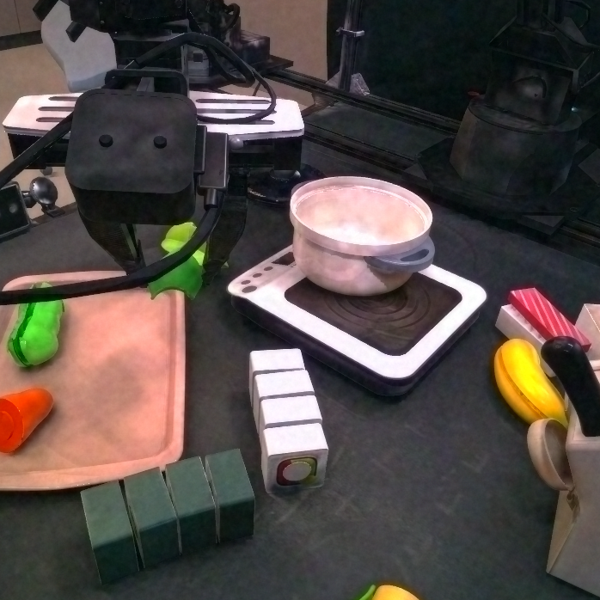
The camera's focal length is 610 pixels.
1. How far do you reckon the dark green block at <142, 487> is from the toy knife at <578, 382> (centimetres)? Leave out the unit.
22.8
2. What's the distance between the spot at pixel <233, 534> and the round container at <346, 233> (centimetres)? Leave out the unit.
30.5
3. Compute the depth of the toy knife at <578, 382> in camera coordinates. In centimetres, please. Leave out the unit.
27.7
4. Let me know whether the round container at <346, 233> is farther from the camera than 100 cm. True or false?
False.
5. Tell me how much more distant the dark green block at <142, 487> is than the spot at pixel <155, 65>. In centimetres, please. Leave out the unit.
5.9
6. What's the camera depth reading for the spot at pixel <557, 100> (centimetres)? Leave out the unit.
64.3
